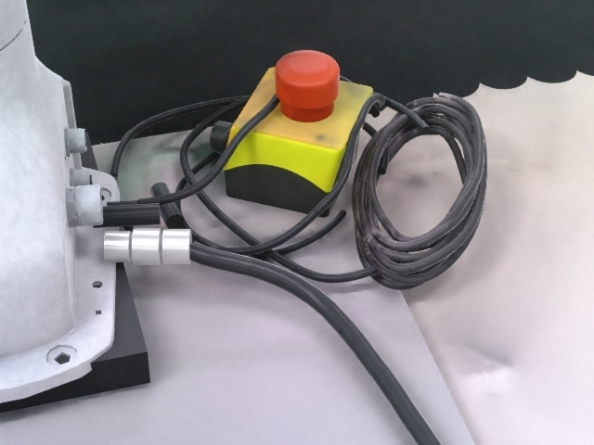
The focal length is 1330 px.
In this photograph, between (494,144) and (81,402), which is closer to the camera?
(81,402)

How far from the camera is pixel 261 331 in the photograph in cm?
76.2

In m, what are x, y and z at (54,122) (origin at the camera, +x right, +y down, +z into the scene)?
(-0.134, -0.055, 0.733)

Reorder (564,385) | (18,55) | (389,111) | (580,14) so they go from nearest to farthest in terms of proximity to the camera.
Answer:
(18,55)
(564,385)
(389,111)
(580,14)

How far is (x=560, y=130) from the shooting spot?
93.3 cm

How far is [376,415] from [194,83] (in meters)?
0.350

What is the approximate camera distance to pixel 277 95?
2.675 ft

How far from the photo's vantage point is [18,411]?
71.5 centimetres

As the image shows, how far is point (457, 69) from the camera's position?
98.9 centimetres

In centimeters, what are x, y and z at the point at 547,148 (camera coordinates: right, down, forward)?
(17.2, -5.1, 91.7)

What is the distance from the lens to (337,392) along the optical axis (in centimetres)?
72.7

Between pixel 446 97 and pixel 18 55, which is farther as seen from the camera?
pixel 446 97

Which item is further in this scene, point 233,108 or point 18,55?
point 233,108

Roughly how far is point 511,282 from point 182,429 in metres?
0.233

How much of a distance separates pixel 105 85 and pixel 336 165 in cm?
24.1

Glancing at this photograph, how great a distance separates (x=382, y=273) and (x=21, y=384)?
0.218 m

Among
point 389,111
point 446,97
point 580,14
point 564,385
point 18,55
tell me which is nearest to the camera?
point 18,55

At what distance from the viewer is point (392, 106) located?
868 millimetres

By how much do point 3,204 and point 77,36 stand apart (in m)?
0.361

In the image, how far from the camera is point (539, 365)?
0.763m

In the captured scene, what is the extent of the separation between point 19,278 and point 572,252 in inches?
13.82

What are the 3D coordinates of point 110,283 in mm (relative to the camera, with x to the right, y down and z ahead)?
(-104, 34, 747)

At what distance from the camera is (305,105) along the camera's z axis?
31.71 inches
